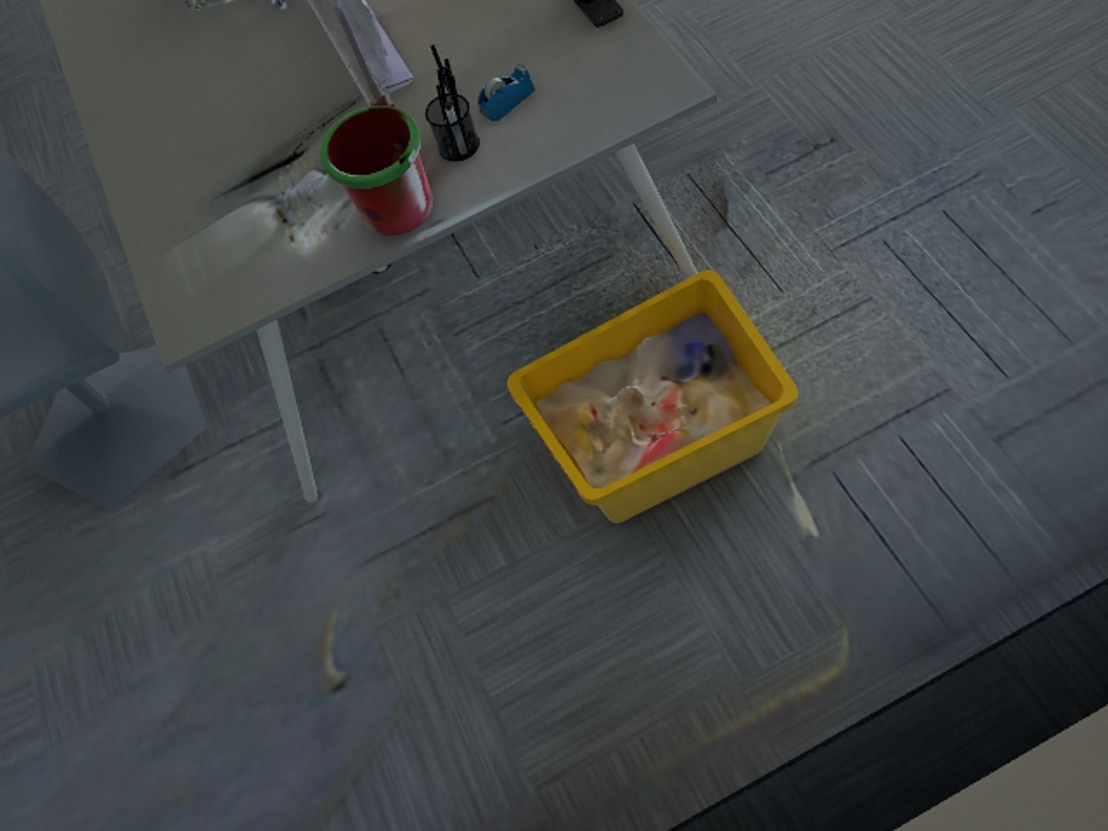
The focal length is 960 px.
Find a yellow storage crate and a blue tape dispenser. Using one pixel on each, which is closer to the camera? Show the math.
Yellow storage crate: pixel (734, 437), depth ≈ 215.9 cm
Blue tape dispenser: pixel (515, 85), depth ≈ 196.1 cm
Compare the depths: 196.1 < 215.9
Closer: blue tape dispenser
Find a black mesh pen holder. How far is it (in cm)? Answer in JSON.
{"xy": [457, 144], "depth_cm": 190.1}
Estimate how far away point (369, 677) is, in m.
2.246
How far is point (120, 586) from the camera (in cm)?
245.8
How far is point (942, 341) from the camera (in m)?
2.427
